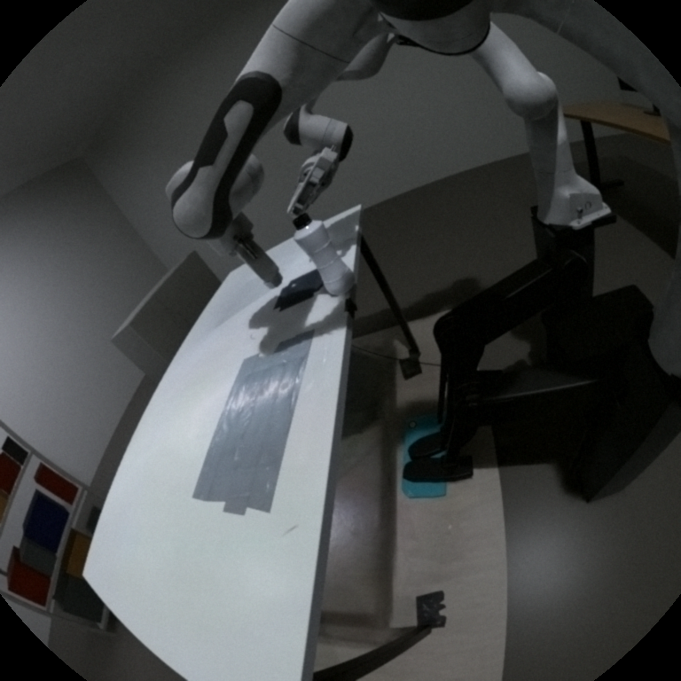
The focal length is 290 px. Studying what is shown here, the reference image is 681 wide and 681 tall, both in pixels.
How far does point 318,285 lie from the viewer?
0.692 meters

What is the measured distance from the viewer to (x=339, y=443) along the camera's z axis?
37.4cm

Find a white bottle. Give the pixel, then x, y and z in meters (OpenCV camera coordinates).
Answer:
(312,239), at (-0.052, -0.188, 0.523)

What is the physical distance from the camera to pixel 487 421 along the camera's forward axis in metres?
0.567

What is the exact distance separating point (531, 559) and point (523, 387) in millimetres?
628

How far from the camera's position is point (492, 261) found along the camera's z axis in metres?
1.620

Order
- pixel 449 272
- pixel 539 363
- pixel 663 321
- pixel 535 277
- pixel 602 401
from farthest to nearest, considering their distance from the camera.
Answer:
pixel 449 272 > pixel 539 363 > pixel 535 277 > pixel 602 401 > pixel 663 321

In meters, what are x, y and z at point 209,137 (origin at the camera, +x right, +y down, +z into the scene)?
(-0.150, -0.233, 0.256)

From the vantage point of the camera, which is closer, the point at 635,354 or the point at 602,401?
the point at 635,354

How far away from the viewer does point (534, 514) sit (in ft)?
2.217

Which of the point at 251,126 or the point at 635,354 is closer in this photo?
the point at 251,126

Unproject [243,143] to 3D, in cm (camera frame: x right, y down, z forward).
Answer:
(-10.8, -22.0, 26.2)

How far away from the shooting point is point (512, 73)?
335mm

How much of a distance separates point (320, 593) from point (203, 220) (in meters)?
0.471

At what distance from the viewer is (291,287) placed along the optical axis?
76.9cm

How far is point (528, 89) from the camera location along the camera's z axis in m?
0.327

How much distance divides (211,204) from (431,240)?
2121 mm

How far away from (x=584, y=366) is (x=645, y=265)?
4.522 ft
